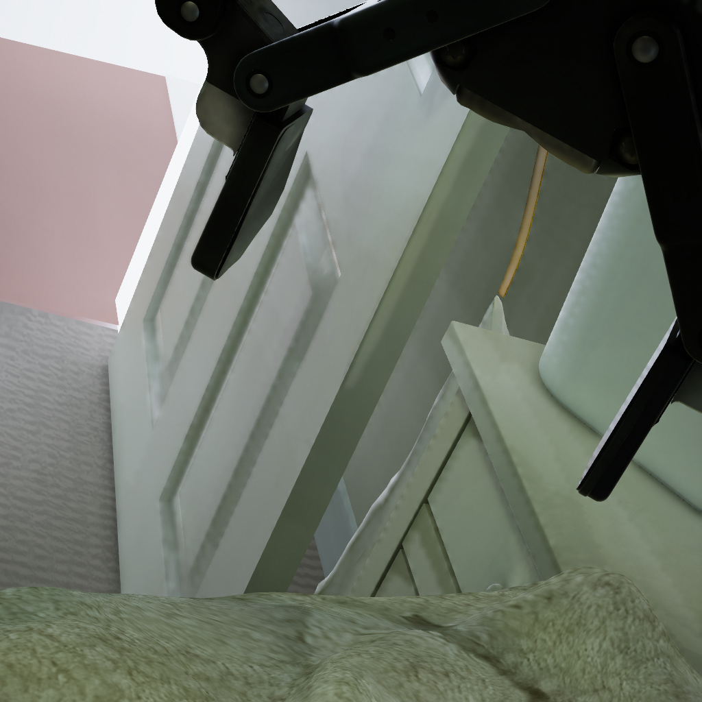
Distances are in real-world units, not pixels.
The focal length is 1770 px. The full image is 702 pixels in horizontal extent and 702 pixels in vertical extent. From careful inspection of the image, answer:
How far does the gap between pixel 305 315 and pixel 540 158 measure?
27.8 cm

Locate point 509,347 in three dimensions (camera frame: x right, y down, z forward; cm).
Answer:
(10.8, -0.2, 120.8)

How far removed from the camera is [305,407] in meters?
1.47

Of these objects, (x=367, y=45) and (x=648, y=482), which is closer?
(x=367, y=45)

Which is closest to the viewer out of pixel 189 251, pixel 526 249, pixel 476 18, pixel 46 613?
pixel 476 18

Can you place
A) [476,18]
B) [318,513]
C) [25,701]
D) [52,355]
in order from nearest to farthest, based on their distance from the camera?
[476,18], [25,701], [318,513], [52,355]

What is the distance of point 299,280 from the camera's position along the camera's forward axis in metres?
1.58

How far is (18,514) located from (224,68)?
1664mm

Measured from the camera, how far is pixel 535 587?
30.99 inches

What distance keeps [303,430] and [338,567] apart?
0.706 ft

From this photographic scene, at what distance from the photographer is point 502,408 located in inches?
44.51

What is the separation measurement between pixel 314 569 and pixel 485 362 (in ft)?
3.19

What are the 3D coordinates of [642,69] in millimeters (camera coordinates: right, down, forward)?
(52, -51, 318)

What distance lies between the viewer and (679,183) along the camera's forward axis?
322mm

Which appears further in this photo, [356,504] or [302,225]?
[356,504]

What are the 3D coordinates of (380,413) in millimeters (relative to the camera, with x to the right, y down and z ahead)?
(35, 73, 2067)

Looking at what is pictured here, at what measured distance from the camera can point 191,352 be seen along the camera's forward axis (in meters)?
1.88

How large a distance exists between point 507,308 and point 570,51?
1503 millimetres

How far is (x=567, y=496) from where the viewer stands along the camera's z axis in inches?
42.12

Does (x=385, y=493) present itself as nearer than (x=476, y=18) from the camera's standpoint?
No

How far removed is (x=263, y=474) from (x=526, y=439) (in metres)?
0.46

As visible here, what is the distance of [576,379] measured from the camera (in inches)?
45.37

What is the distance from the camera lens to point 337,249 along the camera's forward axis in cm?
149.4
